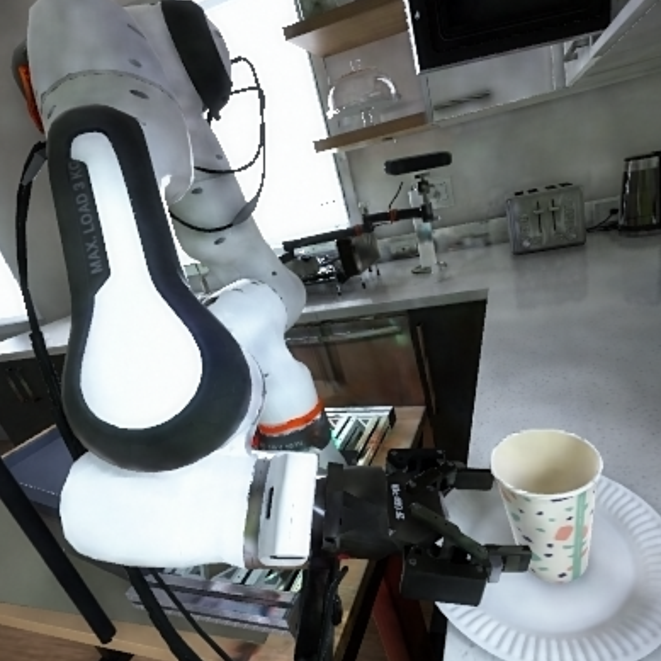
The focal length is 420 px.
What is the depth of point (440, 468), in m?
0.40
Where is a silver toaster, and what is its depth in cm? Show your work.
Position in the image: (532, 221)
Edge pixels: (542, 186), (552, 249)
Apparent size = sqrt((552 - 542)^2 + (249 - 186)^2) = 64 px
Actual size ≈ 23.5 cm
Depth = focal length * actual size / apparent size = 420 * 23.5 / 64 = 154.2 cm
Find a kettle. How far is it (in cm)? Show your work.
Position in the image: (644, 208)
Edge pixels: (650, 151), (650, 229)
Apparent size = 229 - 151 = 78 px
Actual size ≈ 23.7 cm
Depth = focal length * actual size / apparent size = 420 * 23.7 / 78 = 127.6 cm
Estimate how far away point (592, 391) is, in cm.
63.1
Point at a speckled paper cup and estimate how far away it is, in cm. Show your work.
Position in the image: (559, 461)
Edge pixels: (508, 519), (596, 488)
Apparent size = sqrt((596 - 508)^2 + (519 - 488)^2) = 93 px
Actual size ≈ 7.9 cm
Depth = focal length * actual size / apparent size = 420 * 7.9 / 93 = 35.7 cm
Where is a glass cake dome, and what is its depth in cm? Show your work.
Position in the image: (361, 85)
Edge pixels: (331, 87), (386, 73)
Apparent size = sqrt((386 - 331)^2 + (87 - 73)^2) = 57 px
Actual size ≈ 19.9 cm
Depth = focal length * actual size / apparent size = 420 * 19.9 / 57 = 146.6 cm
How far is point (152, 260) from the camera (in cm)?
25.2
